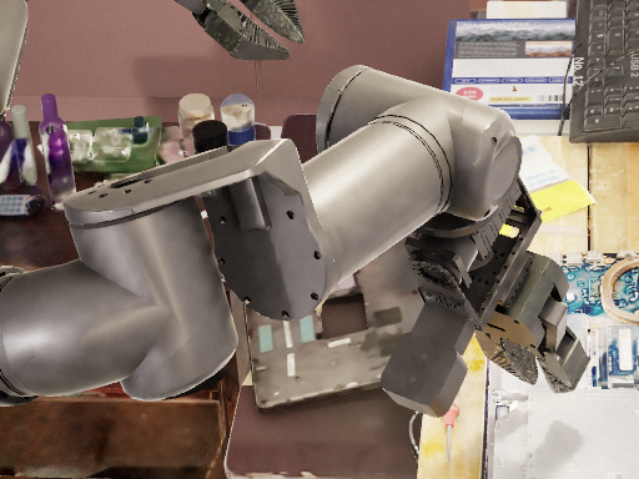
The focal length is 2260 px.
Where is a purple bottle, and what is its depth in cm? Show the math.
Position in the image: (53, 167)
Edge pixels: (42, 154), (69, 150)
Apparent size = √((69 − 42)² + (154 − 150)²) = 27 px
Actual size ≈ 3.6 cm
Distance from the camera = focal length × actual size ÷ apparent size = 2260 × 3.6 ÷ 27 = 301.3 cm
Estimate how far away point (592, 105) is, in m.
2.193
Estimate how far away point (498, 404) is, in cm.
185.8
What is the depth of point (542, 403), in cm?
183.3
